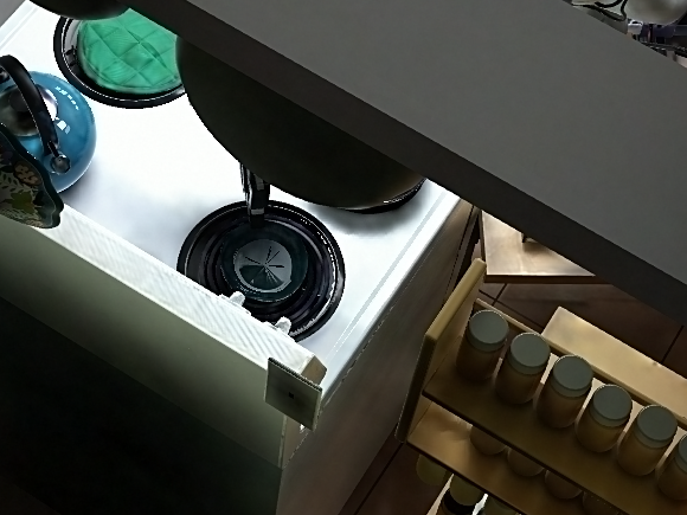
I need to know if the blue kettle at x=61, y=159 is closer than 5 feet to the camera. -> nope
Compute the norm of the vector from the spot at pixel x=468, y=152 to the spice jars at x=572, y=386. -> 2 feet
What's the distance from my viewpoint to the spice jars at x=572, y=386? -> 5 feet
the spot at pixel x=295, y=484 or the spot at pixel x=468, y=152 nearer to camera -> the spot at pixel x=468, y=152
From this vantage point, how far off is the spot at pixel x=55, y=449? -> 9 feet
Which object, the spot at pixel x=408, y=143 or the spot at pixel x=194, y=181, has more distance to the camera? -> the spot at pixel x=194, y=181
